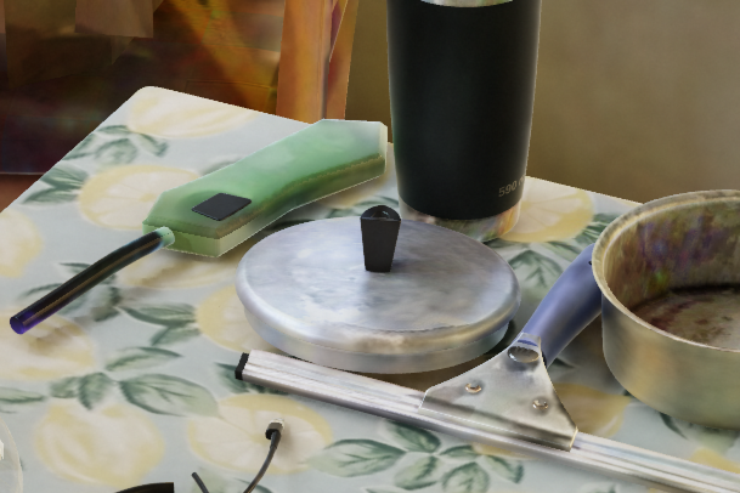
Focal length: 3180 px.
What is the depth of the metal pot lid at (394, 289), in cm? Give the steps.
Actual span ≈ 15.6 cm
Edges: (236, 289), (520, 289)
Span in the image = 520 - 236 = 284 px
Distance = focal length · actual span / span in the image = 3180 · 15.6 / 284 = 174.7 cm
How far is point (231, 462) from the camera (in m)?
1.650
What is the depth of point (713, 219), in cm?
176.8
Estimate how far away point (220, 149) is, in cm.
193.0
